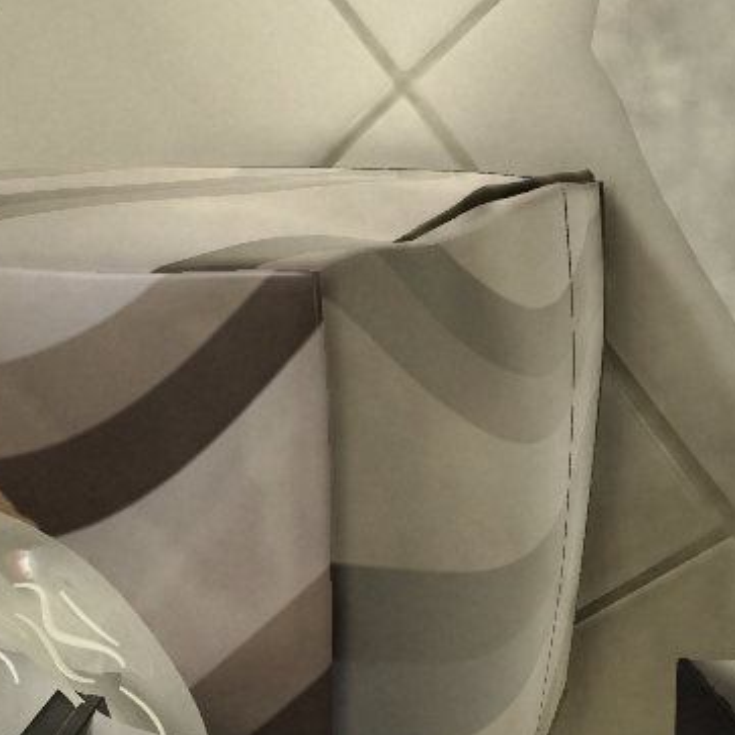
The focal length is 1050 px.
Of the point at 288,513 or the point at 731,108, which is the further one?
the point at 731,108

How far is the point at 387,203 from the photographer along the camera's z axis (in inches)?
5.36

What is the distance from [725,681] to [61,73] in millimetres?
202

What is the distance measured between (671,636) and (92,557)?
15.3 centimetres

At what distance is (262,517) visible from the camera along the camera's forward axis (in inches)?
3.70

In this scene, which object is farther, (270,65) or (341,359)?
(270,65)

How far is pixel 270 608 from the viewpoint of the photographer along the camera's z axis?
9.6 cm

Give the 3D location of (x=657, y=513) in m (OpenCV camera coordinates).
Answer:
(0.059, 0.030, 0.214)

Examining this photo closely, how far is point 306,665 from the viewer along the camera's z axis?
0.096 m

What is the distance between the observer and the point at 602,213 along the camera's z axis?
202 mm

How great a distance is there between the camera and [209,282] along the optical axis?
0.299 ft

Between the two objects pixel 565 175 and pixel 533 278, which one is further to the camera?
pixel 565 175

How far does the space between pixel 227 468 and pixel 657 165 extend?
131mm

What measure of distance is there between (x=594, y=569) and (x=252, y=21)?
13.7 centimetres

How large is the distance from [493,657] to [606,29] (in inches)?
4.59

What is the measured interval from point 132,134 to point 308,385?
17.0cm

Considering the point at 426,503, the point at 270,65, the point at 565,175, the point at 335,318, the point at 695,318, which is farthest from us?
the point at 270,65

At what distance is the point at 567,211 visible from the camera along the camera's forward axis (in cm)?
17.4

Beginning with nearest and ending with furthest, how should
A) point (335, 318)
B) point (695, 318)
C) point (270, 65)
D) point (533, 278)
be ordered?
1. point (335, 318)
2. point (533, 278)
3. point (695, 318)
4. point (270, 65)

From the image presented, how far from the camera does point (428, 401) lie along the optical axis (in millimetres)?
112

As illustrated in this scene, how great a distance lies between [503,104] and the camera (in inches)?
8.21

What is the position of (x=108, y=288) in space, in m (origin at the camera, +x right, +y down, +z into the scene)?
(-0.023, -0.007, 0.095)

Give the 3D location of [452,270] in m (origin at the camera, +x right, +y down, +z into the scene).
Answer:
(0.010, -0.011, 0.121)
